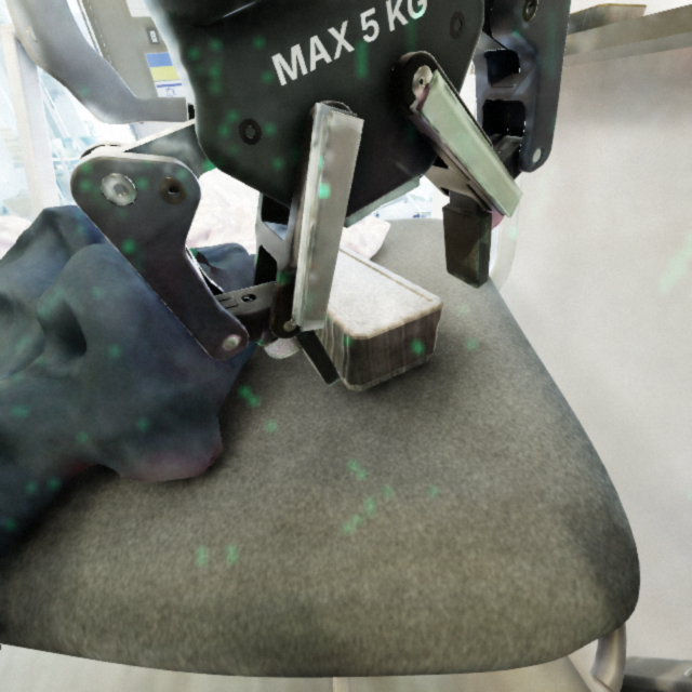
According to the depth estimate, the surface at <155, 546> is 127 mm from the camera.
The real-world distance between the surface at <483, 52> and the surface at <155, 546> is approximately 215 mm.
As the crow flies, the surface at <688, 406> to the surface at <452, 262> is 357 mm.
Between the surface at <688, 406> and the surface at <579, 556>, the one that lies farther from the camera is the surface at <688, 406>.
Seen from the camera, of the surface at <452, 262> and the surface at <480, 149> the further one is the surface at <452, 262>.
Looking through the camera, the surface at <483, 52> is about 108 mm away.
